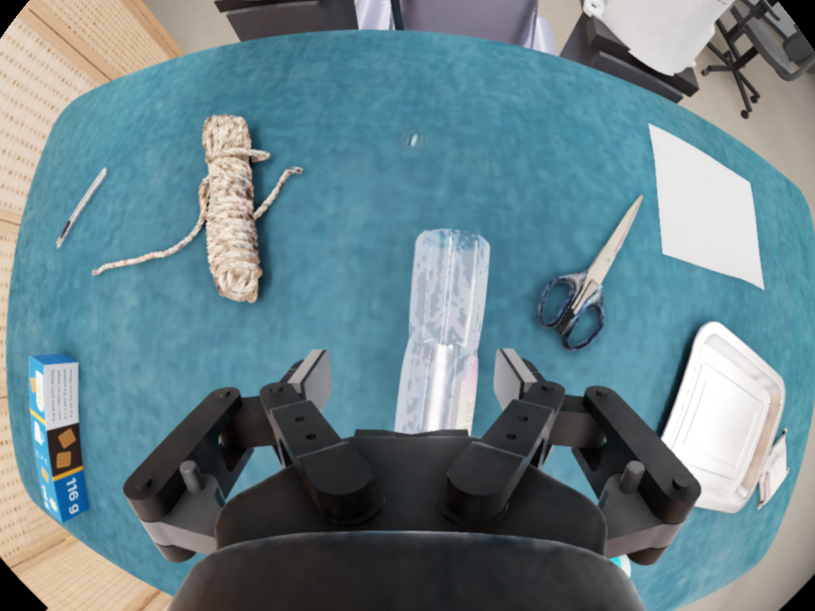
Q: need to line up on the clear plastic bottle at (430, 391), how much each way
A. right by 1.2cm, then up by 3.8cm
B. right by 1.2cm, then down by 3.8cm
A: B
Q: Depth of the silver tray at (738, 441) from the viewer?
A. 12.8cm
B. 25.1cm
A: B
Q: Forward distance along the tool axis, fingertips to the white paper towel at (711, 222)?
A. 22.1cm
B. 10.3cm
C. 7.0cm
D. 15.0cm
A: D
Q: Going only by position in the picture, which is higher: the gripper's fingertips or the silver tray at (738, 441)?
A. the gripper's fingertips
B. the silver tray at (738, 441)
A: A
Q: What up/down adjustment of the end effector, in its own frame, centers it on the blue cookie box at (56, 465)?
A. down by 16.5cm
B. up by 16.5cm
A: A
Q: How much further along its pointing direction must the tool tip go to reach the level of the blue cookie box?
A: 0.7cm
